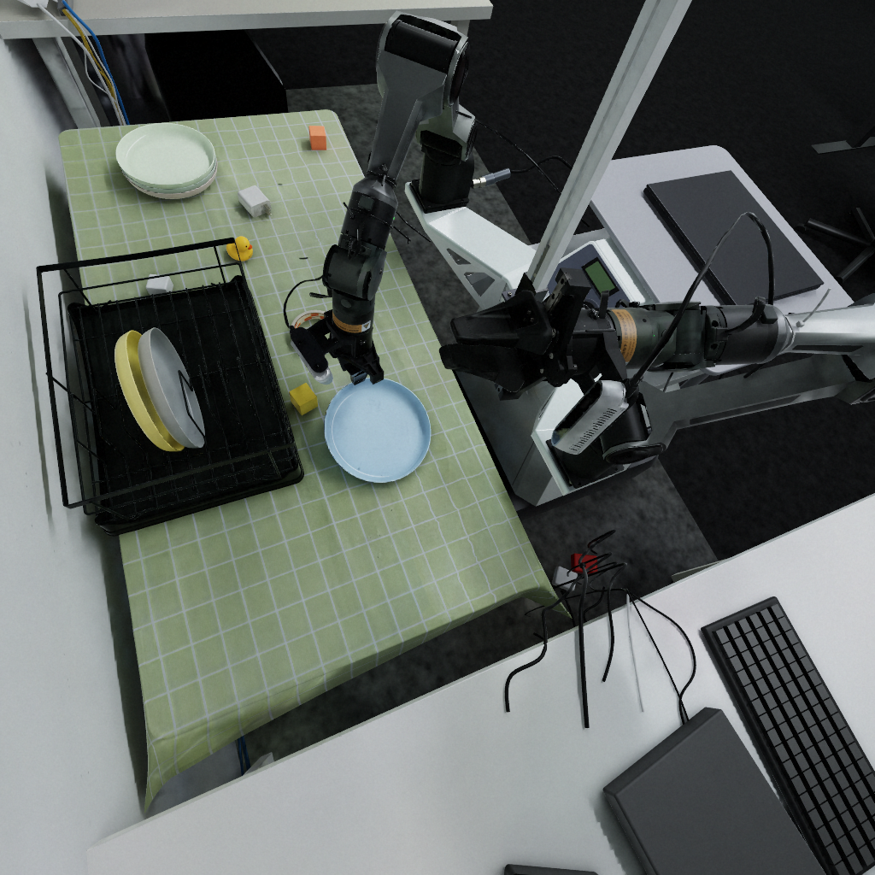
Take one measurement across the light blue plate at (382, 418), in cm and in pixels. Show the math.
True span: about 18.3 cm
Opposite edges: (324, 430), (430, 430)
Span in the image = 430 - 324 = 106 px
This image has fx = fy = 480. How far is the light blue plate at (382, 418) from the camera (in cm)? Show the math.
Distance = focal length * true span / span in the image = 480 * 18.3 / 106 = 82.9 cm
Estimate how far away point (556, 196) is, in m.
2.18
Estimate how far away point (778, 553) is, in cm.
78.4
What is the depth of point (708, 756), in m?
0.61
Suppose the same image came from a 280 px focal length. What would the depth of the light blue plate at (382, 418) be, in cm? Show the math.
Distance = focal length * true span / span in the image = 280 * 18.3 / 106 = 48.3 cm
